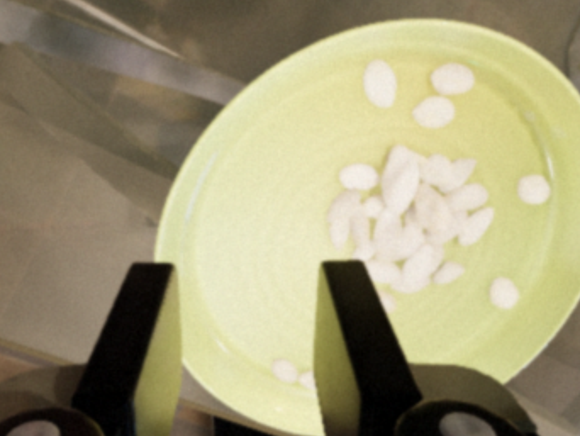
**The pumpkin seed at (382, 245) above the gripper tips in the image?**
Yes.

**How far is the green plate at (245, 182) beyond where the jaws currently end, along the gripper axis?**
12.3 cm.

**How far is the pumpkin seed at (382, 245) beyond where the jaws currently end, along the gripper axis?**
12.8 cm.

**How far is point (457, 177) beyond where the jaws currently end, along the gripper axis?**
13.0 cm.

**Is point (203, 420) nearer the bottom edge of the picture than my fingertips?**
Yes.

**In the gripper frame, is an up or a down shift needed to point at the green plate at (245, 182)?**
Down.

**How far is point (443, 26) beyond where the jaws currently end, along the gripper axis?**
10.8 cm.

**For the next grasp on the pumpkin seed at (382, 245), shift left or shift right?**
Right.

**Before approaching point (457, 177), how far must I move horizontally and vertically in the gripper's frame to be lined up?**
8.7 cm right; 1.0 cm down.

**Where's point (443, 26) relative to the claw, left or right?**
Right.

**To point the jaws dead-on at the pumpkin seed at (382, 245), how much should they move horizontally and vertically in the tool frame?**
5.9 cm right; 3.9 cm down.

